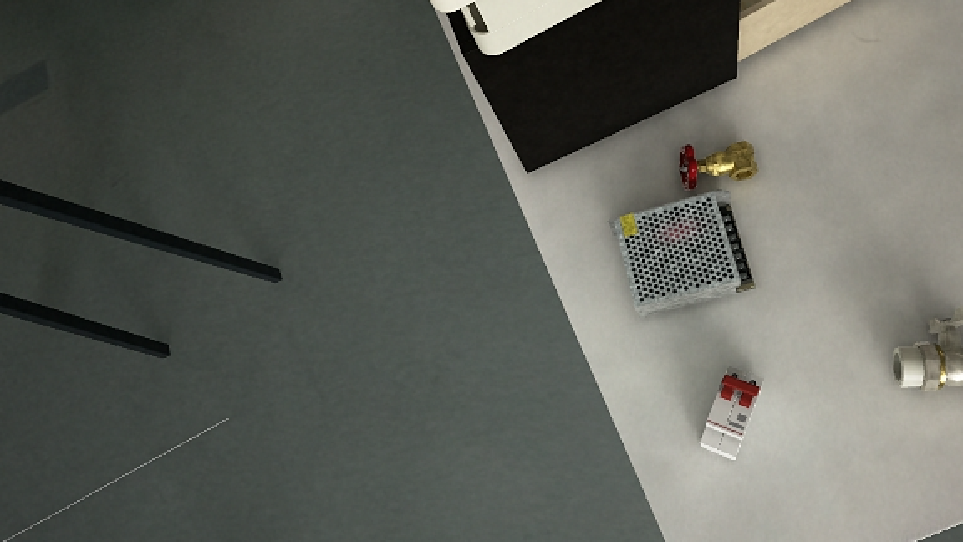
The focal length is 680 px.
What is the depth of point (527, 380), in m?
1.506
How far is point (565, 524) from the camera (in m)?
1.395
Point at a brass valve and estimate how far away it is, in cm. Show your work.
Location: (736, 154)
Edges: (679, 169), (753, 154)
Size in pixels = √((753 − 679)² + (169 − 154)²) = 76 px
Physical size ≈ 7.8 cm
Depth = focal length × physical size ÷ size in pixels = 680 × 7.8 ÷ 76 = 69.8 cm
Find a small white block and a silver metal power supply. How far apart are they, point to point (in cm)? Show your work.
Small white block: pixel (718, 429), depth ≈ 61.0 cm
Silver metal power supply: pixel (677, 243), depth ≈ 69.1 cm
Gap in the image plane ≈ 17.3 cm
Depth gap = 69.1 − 61.0 = 8.1 cm
Total distance = √(gap in the image plane² + depth gap²) = √(17.3² + 8.1²) = 19.1 cm
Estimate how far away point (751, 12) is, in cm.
70.1
